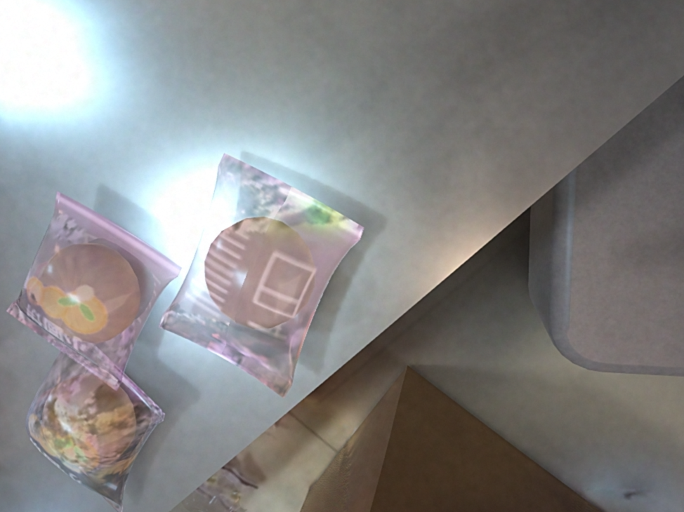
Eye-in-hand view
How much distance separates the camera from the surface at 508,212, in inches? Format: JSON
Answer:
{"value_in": 8.4}
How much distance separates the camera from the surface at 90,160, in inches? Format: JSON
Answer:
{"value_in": 10.2}
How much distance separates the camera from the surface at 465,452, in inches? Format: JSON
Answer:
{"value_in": 29.1}
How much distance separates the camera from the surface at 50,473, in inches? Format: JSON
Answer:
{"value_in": 12.1}
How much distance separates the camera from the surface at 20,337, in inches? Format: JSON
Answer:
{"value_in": 11.5}
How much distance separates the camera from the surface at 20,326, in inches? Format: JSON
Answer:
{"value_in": 11.5}
